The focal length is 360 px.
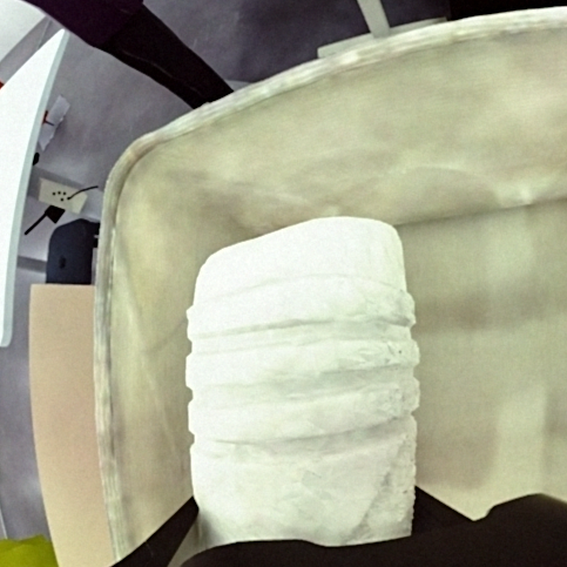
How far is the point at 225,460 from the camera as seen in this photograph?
10.0cm

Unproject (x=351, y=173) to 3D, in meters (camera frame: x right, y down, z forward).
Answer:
(0.029, -0.046, 0.145)

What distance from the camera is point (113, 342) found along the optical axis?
12.6cm

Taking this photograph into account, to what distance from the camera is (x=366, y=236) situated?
11.1cm

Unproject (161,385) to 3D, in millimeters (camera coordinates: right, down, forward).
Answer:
(-51, 44, 144)

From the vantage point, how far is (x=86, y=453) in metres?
0.310

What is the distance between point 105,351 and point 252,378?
0.196ft

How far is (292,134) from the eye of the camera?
119 mm

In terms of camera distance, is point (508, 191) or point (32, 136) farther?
point (32, 136)

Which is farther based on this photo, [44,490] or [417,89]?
[44,490]

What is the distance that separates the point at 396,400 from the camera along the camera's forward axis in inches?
4.15

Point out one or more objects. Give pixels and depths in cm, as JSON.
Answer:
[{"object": "white rolled towel", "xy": [311, 337], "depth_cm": 10.1}]

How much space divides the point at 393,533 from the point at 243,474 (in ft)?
0.181

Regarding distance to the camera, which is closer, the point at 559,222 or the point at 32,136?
the point at 559,222

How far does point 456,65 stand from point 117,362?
0.152m

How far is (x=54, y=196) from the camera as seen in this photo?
1.995 feet

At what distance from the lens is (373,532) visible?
93 mm

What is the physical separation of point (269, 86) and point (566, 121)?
0.108m
